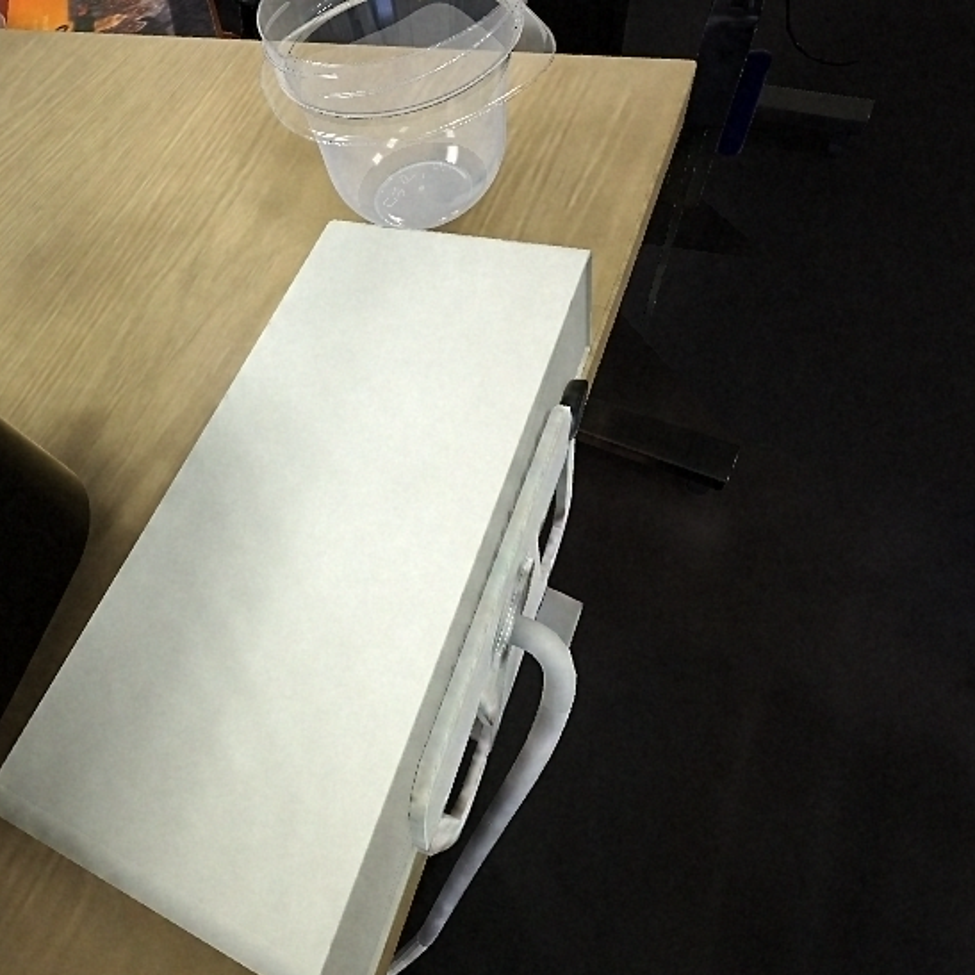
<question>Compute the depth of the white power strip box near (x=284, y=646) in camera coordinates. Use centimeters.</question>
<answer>11.6</answer>
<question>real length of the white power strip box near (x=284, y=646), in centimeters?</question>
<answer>16.2</answer>
